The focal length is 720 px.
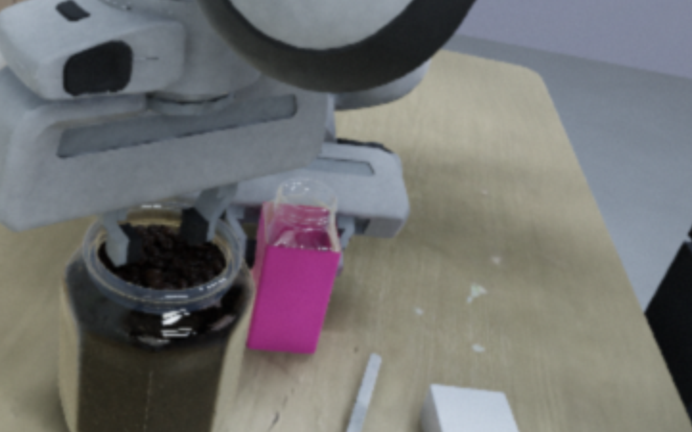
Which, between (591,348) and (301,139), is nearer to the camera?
(301,139)

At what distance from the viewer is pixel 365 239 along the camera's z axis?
2.383 ft

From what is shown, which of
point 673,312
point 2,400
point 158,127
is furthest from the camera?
point 673,312

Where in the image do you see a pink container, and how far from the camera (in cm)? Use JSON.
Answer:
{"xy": [301, 287], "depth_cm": 53.5}

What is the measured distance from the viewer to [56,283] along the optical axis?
0.57m

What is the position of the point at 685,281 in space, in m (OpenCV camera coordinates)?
(0.366, 0.069, 0.854)

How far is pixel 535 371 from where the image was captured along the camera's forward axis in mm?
624

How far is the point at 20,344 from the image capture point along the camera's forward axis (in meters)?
0.51

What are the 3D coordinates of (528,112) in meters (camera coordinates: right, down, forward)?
(0.263, -0.153, 1.091)

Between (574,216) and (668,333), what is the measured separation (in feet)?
0.54

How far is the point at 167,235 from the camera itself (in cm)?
45.1

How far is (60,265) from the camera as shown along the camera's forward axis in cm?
59.0

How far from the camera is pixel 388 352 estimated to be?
0.60m

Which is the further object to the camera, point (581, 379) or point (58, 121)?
point (581, 379)

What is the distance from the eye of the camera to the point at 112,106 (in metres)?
0.32

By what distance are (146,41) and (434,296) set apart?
0.43 metres

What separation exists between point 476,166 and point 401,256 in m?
0.24

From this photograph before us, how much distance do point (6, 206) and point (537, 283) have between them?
21.08 inches
